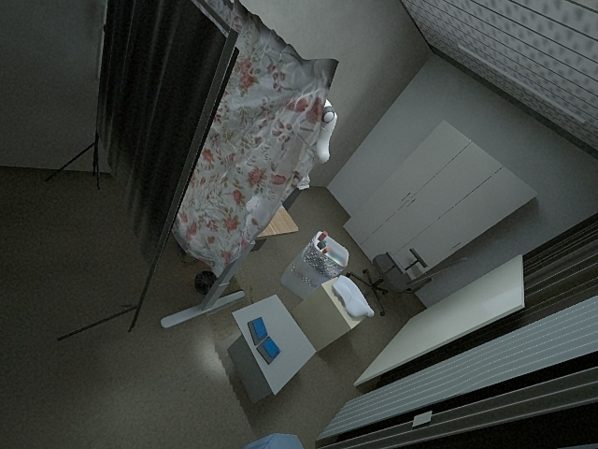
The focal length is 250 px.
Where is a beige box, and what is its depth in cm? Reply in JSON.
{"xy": [344, 297], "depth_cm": 196.7}
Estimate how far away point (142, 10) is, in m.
1.013
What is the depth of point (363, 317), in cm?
201.9
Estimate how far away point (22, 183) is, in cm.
177.4
